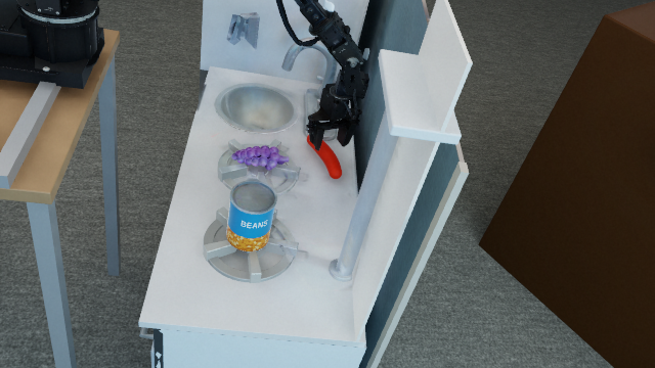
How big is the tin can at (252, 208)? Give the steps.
Real size ≈ 10.1 cm
Edge pixels: (248, 251), (255, 179)
Size in the image = √((255 − 248)² + (251 − 179)²) = 72 px
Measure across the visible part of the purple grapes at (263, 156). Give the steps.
Real size ≈ 8.1 cm
Edge pixels: (239, 150), (287, 162)
Size in the image = √((287 − 239)² + (162 − 150)²) = 49 px
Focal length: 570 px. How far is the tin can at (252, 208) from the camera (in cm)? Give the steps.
Distance from the camera = focal length × real size / size in the image = 570 × 10.1 / 72 = 80.0 cm
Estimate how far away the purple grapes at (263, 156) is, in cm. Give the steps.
Distance from the camera = focal length × real size / size in the image = 570 × 8.1 / 49 = 94.2 cm
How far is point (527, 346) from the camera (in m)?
1.413
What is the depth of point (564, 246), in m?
1.415
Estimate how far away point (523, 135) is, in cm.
211.8
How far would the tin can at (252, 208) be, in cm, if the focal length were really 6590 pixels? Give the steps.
Distance from the camera = focal length × real size / size in the image = 6590 × 10.1 / 72 = 924.4 cm
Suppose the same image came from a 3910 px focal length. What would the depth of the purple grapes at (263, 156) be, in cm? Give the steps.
Distance from the camera = focal length × real size / size in the image = 3910 × 8.1 / 49 = 646.3 cm
